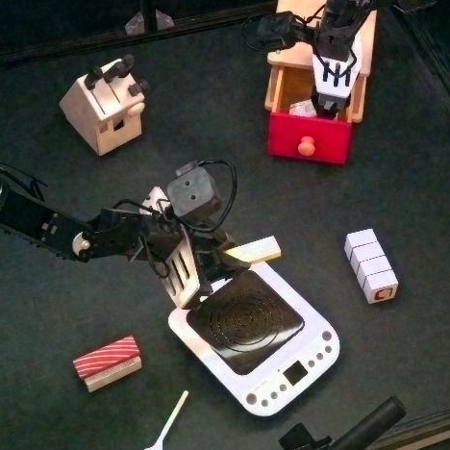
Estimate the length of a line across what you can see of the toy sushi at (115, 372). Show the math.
Actual size ≈ 7.0 cm
Edge pixels: (85, 386), (140, 361)
Size in the image = √((140 − 85)² + (386 − 361)²) = 60 px
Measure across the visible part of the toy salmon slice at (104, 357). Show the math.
Actual size ≈ 7.5 cm
Edge pixels: (77, 370), (136, 344)
Size in the image = √((136 − 77)² + (370 − 344)²) = 64 px
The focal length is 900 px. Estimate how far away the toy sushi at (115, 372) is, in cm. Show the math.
Distance = focal length × actual size ÷ size in the image = 900 × 7.0 ÷ 60 = 105.0 cm
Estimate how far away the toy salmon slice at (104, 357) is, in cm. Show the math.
Distance = focal length × actual size ÷ size in the image = 900 × 7.5 ÷ 64 = 105.5 cm
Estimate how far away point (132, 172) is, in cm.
128.7
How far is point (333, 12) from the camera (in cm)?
112.6
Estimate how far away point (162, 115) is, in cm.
135.5
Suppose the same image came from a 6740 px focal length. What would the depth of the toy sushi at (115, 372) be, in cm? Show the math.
Distance = focal length × actual size ÷ size in the image = 6740 × 7.0 ÷ 60 = 786.3 cm
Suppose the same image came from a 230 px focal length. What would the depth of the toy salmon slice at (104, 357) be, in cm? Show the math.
Distance = focal length × actual size ÷ size in the image = 230 × 7.5 ÷ 64 = 27.0 cm
